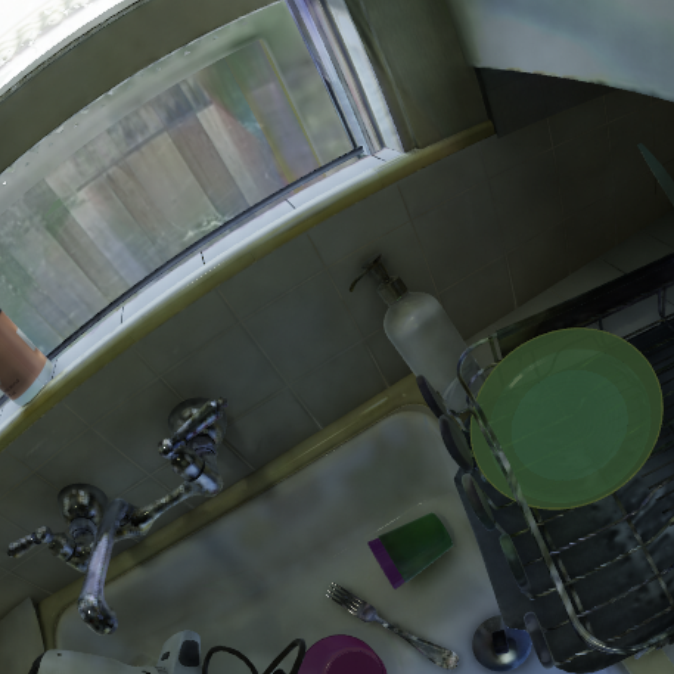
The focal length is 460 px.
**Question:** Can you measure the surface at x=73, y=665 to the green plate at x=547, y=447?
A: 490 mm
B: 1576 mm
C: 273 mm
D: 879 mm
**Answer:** A

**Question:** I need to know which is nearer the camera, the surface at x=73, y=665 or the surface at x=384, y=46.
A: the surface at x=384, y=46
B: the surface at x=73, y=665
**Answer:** B

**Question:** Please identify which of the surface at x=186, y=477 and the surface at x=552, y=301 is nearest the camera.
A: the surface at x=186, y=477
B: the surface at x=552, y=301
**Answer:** A

